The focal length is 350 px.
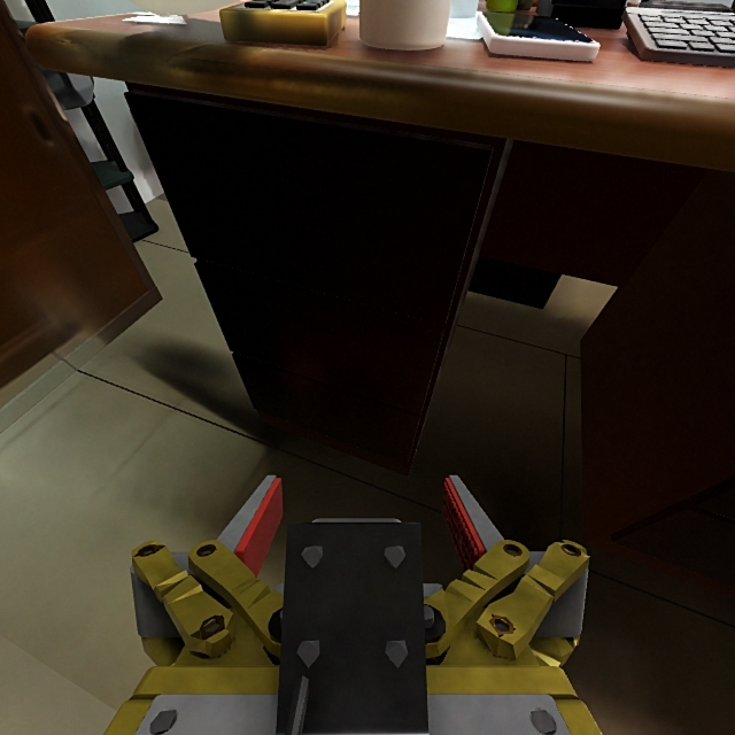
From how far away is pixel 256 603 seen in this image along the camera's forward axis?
0.095m

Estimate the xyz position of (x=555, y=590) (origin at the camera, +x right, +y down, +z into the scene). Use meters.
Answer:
(0.054, 0.065, 0.100)

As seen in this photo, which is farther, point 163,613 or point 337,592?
point 163,613

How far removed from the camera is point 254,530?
5.40 inches

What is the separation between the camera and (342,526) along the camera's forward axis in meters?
0.070

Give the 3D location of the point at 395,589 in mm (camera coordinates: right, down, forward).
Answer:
(5, 43, 67)

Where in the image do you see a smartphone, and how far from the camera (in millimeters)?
(565,46), 249 millimeters

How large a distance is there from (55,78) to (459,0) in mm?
1102

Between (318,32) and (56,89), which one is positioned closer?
(318,32)

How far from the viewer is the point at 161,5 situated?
264 millimetres

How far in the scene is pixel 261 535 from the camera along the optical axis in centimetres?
14.6

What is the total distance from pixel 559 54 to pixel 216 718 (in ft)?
1.272

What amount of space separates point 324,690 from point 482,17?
18.79 inches

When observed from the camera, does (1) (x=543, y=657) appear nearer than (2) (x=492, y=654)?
No

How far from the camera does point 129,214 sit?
1493mm

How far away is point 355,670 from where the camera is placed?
0.064 meters

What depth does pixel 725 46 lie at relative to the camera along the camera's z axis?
0.256 m

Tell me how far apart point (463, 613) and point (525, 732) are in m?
0.029
